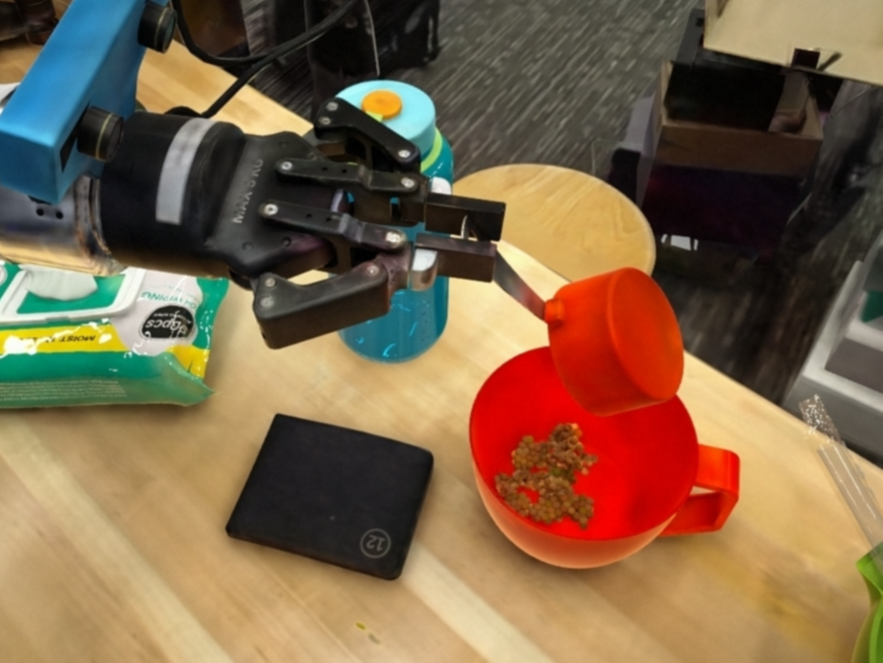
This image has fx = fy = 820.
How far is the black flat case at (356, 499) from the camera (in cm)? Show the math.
Real size ~ 12.0 cm
Edges: (251, 471), (418, 517)
Size in pixels = sqrt((418 - 251)**2 + (517 - 471)**2) = 173 px
Depth = focal length * real size / size in pixels = 820 * 12.0 / 173 = 56.9 cm
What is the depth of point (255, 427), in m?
0.606
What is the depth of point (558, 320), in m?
0.407
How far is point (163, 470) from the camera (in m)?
0.583
